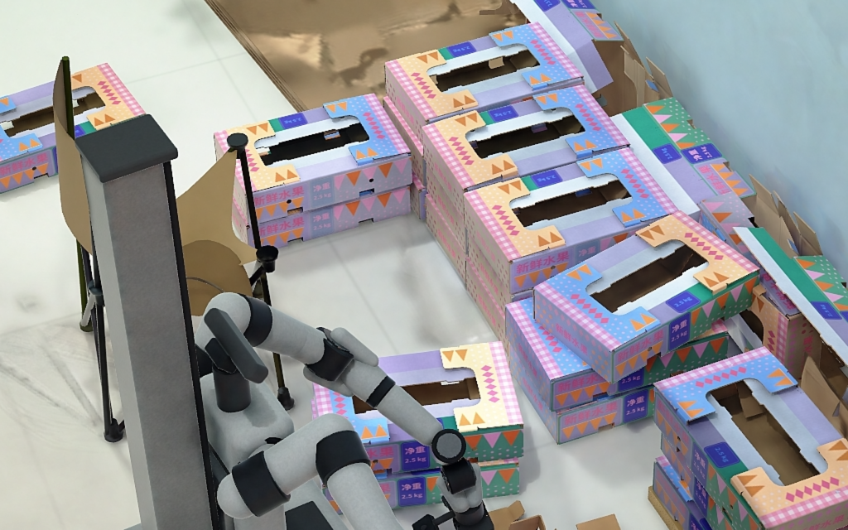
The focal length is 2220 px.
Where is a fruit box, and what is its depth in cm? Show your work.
Position in the image: (463, 171)
Opposite edges: (434, 175), (600, 106)
Span in pixels = sqrt((600 - 434)^2 + (175 - 106)^2) = 180 px
Physical span: about 41.0 cm
Distance = focal length * physical span / span in pixels = 2220 * 41.0 / 180 = 505.7 cm
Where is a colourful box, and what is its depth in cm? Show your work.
Position in the image: (600, 314)
Opposite edges: (560, 342), (731, 247)
Span in pixels = sqrt((731 - 560)^2 + (342 - 247)^2) = 196 px
Physical span: about 41.4 cm
Distance = focal length * physical span / span in pixels = 2220 * 41.4 / 196 = 468.9 cm
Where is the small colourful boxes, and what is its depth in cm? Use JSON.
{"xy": [299, 156], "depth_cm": 519.5}
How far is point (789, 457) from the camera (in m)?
4.22
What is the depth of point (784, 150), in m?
4.81
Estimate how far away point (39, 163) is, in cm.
527.8
